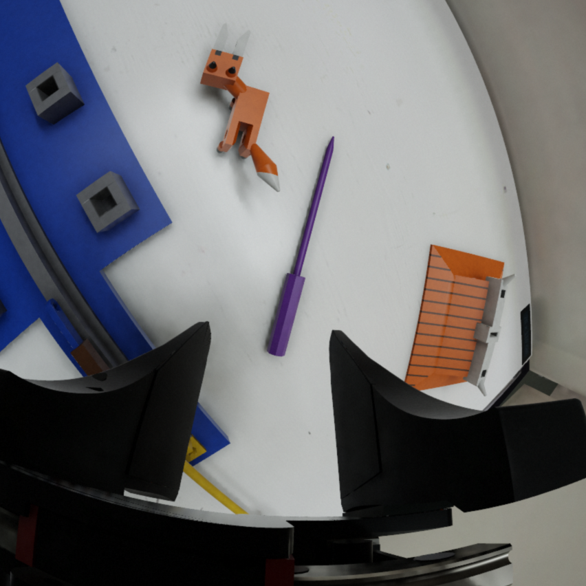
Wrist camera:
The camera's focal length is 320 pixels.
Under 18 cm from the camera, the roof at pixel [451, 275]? No.
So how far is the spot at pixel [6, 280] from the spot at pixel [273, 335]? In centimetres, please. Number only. 21.4
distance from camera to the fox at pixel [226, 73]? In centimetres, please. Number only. 17.3
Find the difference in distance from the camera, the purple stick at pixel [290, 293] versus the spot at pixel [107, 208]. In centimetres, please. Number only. 6.1
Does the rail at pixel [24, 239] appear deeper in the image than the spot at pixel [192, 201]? No.
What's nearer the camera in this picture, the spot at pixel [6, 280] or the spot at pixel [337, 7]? spot at pixel [6, 280]
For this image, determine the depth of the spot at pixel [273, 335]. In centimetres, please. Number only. 25.5
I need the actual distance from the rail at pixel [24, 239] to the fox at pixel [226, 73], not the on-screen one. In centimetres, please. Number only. 16.5
